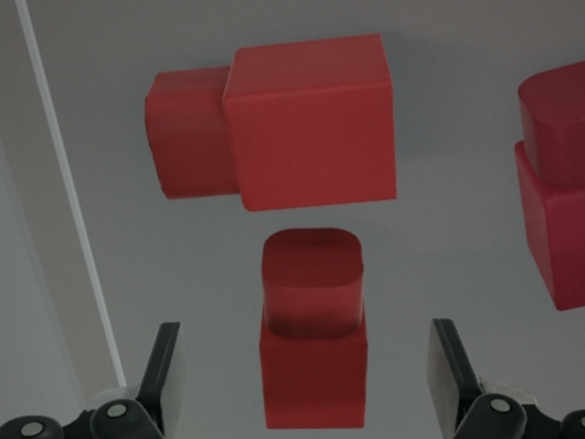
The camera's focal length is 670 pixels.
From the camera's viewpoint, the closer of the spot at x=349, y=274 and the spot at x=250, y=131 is the spot at x=250, y=131.
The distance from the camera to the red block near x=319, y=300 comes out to 18.4 cm.
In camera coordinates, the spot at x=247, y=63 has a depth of 16.4 cm.
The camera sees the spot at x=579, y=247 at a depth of 17.0 cm.
